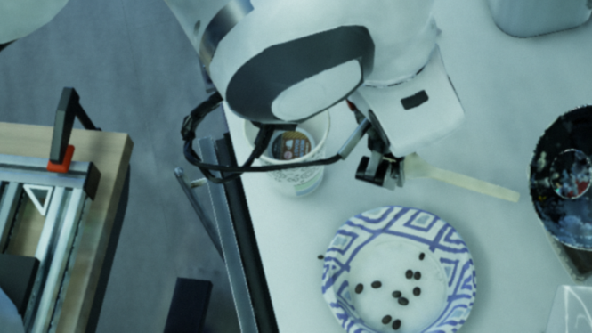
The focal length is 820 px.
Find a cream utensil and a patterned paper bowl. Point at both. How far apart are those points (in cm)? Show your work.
Cream utensil: at (410, 172), depth ~ 83.5 cm
Patterned paper bowl: at (445, 268), depth ~ 83.7 cm
Offset across the image ~ 10.5 cm
Depth offset = 83.7 - 83.5 = 0.2 cm
Total distance = sqrt(offset across the image**2 + depth offset**2) = sqrt(10.5**2 + 0.2**2) = 10.5 cm
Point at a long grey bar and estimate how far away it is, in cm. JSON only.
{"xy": [249, 311], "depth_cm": 89.3}
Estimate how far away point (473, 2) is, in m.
0.995
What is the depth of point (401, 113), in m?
0.631
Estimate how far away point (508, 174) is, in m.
0.887
